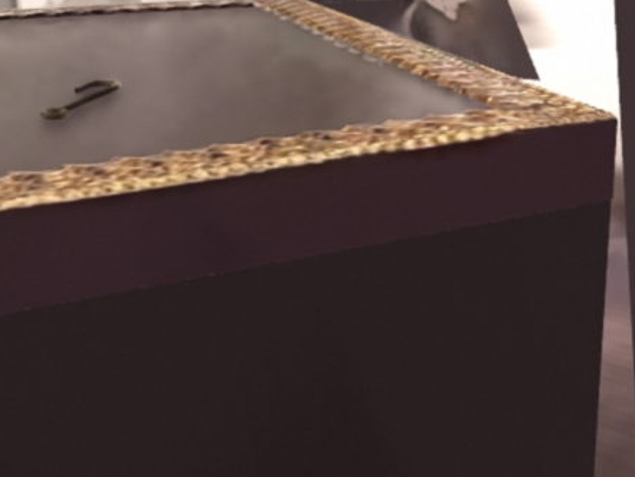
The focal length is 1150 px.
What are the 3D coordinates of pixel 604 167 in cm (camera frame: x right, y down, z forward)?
(8.2, -2.0, 32.7)

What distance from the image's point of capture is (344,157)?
0.943 feet

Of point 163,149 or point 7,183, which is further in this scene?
point 163,149

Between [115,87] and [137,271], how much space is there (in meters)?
0.115

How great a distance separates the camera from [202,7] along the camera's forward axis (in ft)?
1.783

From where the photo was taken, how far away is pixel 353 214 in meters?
0.293

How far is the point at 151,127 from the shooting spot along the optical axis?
32.2 cm

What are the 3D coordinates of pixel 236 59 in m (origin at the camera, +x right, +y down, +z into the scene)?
(-0.030, -0.065, 0.418)

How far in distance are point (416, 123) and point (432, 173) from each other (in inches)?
0.82

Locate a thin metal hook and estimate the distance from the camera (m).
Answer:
(62, 110), 0.335 m

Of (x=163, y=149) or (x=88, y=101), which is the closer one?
(x=163, y=149)

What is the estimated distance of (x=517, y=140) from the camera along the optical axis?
0.310 m

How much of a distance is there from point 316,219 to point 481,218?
0.051 meters

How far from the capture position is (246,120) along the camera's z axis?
328mm

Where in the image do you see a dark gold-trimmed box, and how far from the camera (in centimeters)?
(311, 98), 35.4 centimeters

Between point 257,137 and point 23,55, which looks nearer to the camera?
point 257,137

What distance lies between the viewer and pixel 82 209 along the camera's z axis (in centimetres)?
26.0

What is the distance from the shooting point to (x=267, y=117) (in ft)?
1.087

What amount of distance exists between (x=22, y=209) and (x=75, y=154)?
0.045 m
